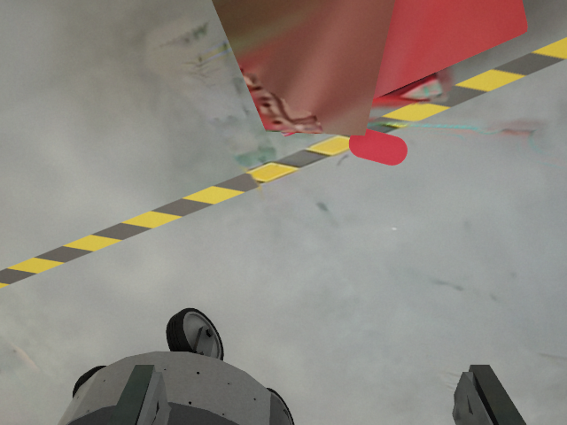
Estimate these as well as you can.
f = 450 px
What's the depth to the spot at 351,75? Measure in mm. ~521 mm
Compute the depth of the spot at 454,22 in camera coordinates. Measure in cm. ~50.8 cm
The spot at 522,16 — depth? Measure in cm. ~50.5 cm
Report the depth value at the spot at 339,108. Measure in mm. ~535 mm
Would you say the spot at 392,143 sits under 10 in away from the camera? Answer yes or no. no
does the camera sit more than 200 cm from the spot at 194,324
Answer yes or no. no
